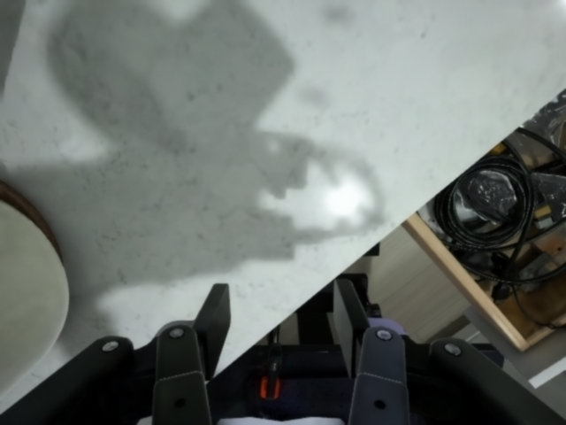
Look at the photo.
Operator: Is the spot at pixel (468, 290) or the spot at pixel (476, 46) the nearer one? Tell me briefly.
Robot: It's the spot at pixel (476, 46).
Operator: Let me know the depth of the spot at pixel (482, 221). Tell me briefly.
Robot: The camera is 0.434m from the spot at pixel (482, 221).
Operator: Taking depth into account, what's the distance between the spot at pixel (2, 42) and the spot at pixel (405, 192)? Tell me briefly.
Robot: About 0.363m apart.
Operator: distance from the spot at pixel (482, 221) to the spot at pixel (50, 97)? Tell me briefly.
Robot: About 0.541m, straight-line.
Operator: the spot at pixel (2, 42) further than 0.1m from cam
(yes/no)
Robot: Yes.
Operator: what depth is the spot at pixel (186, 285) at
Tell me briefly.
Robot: 0.292m.
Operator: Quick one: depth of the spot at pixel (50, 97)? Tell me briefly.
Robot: It's roughly 0.249m from the lens.
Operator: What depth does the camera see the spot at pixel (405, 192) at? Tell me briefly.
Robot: Maybe 0.265m.
